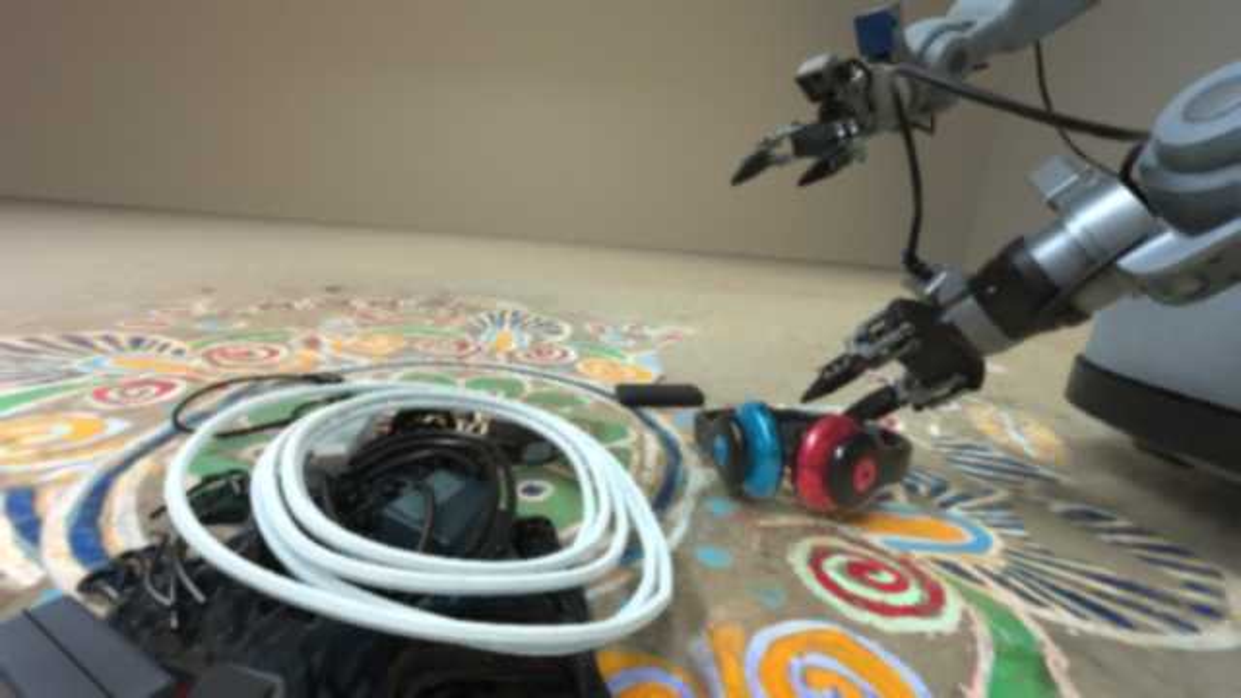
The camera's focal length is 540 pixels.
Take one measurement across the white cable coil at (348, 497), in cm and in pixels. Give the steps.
Actual size ≈ 23.3 cm
Edges: (170, 467), (668, 552)
Size in pixels = √((668 − 170)² + (552 − 467)²) = 505 px
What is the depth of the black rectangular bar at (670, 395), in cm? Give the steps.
Actual size ≈ 10.3 cm
Edges: (615, 395), (705, 395)
Size in pixels = 705 − 615 = 90 px
Depth = focal length × actual size / size in pixels = 540 × 10.3 / 90 = 61.8 cm
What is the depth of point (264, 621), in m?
0.227
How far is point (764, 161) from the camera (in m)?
0.648
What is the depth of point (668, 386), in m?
0.630
